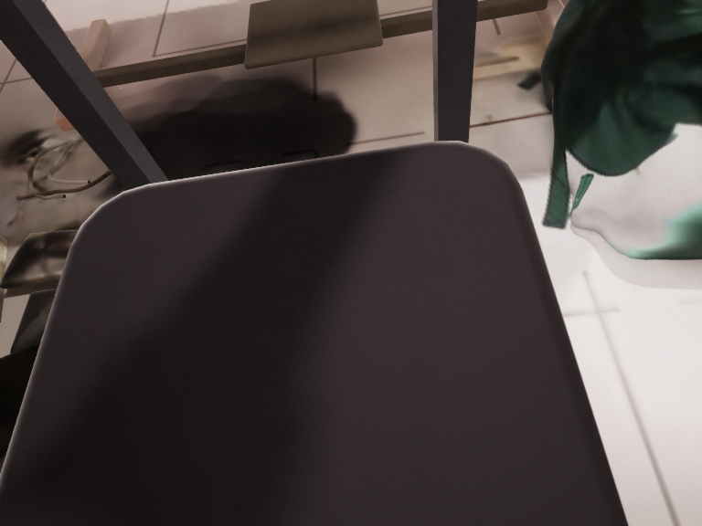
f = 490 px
Input: Tell me the distance between the spot at (369, 397) and the spot at (362, 234).
1) 9.8 cm 2) 4.9 cm
Output: 1) 9.8 cm
Input: What distance is the spot at (431, 265) from the camera at?
1) 7.0 cm 2) 27.3 cm 3) 53.9 cm 4) 13.8 cm
Output: 2) 27.3 cm
Input: What is the distance between the camera and the spot at (362, 234)?
1) 14.6 cm 2) 29.2 cm 3) 58.2 cm
Output: 2) 29.2 cm
